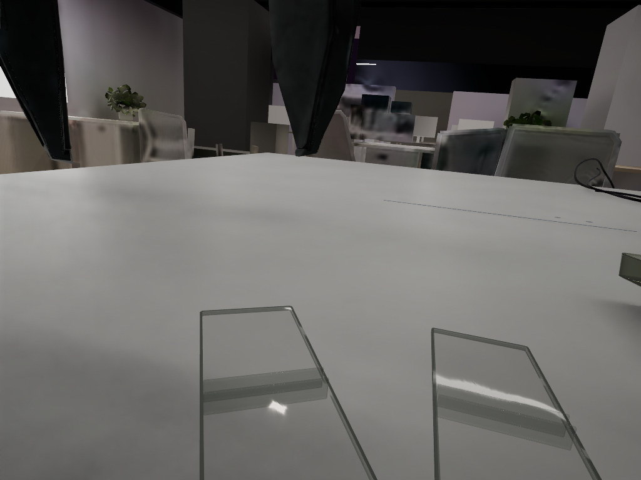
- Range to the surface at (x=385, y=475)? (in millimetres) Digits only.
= 98
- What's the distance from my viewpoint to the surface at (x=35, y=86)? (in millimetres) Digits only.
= 64
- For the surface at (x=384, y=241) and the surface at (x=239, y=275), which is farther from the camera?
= surface at (x=384, y=241)
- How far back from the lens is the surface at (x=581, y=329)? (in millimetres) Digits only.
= 188
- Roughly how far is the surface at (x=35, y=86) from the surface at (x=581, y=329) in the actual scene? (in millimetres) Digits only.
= 227
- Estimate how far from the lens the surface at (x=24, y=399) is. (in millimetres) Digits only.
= 113
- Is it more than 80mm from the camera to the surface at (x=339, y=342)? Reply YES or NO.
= YES.
